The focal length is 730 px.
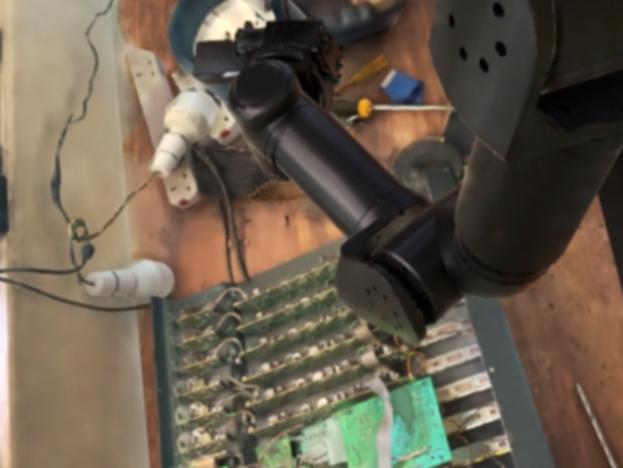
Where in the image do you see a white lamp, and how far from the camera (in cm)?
(188, 108), 102.4 cm

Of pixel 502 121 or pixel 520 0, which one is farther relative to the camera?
pixel 502 121

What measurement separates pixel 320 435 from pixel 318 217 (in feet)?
0.937

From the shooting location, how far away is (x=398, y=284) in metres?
0.567

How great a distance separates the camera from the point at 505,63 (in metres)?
0.321

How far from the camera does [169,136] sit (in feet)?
3.360

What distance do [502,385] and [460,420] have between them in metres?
0.091

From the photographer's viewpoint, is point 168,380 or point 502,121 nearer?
point 502,121

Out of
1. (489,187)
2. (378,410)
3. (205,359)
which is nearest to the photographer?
(489,187)

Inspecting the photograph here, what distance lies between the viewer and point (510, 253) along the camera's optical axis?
0.488 m

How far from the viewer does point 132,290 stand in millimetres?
1002

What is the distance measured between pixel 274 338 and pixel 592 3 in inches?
27.52

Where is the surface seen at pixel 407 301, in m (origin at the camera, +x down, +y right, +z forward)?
(0.051, 0.074, 0.564)

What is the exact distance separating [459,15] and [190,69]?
2.213 feet

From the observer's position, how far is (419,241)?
0.575 m

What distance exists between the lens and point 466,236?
0.510m

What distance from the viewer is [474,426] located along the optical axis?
801 millimetres

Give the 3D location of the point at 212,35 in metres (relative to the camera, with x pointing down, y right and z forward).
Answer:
(-0.262, -0.129, 0.964)
